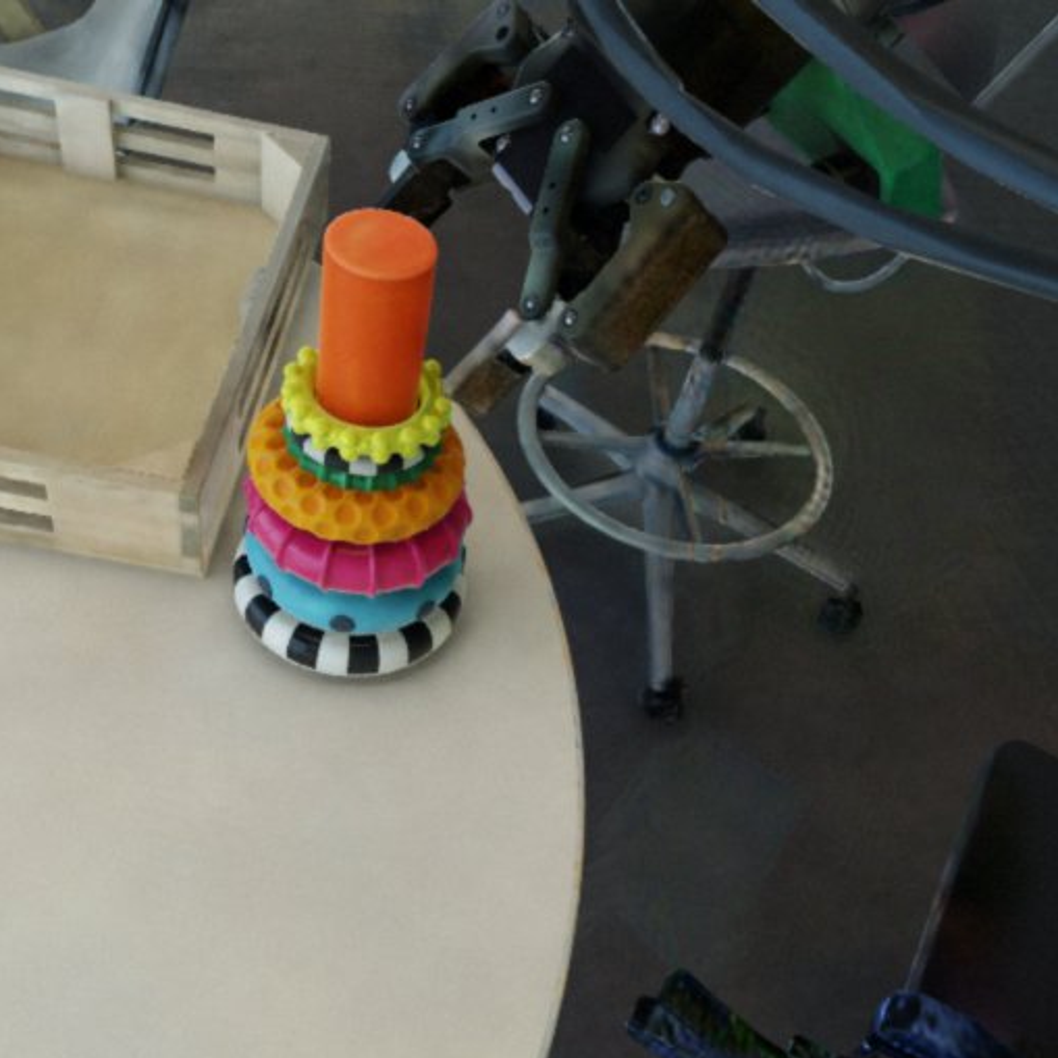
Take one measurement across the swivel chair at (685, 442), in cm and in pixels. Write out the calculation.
Physical span ≈ 50.0 cm
Opposite edges: (518, 421), (831, 461)
Span in the image = √((831 - 518)² + (461 - 421)²) = 316 px
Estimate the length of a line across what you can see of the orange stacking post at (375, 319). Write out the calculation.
Physical span ≈ 7.8 cm
Opposite edges: (371, 427), (381, 209)
Span in the image = √((381 - 371)² + (427 - 209)²) = 218 px
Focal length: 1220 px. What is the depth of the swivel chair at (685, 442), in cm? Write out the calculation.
Depth = focal length · physical span / span in the image = 1220 · 50.0 / 316 = 193.0 cm
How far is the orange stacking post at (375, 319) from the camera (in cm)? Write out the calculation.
Depth = focal length · physical span / span in the image = 1220 · 7.8 / 218 = 43.7 cm
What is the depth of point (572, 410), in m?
2.096
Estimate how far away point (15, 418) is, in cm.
59.9
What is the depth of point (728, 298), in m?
1.677
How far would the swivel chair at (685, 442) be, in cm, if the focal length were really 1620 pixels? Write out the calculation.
Depth = focal length · physical span / span in the image = 1620 · 50.0 / 316 = 256.3 cm
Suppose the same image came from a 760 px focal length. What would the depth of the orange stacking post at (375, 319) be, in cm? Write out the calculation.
Depth = focal length · physical span / span in the image = 760 · 7.8 / 218 = 27.2 cm
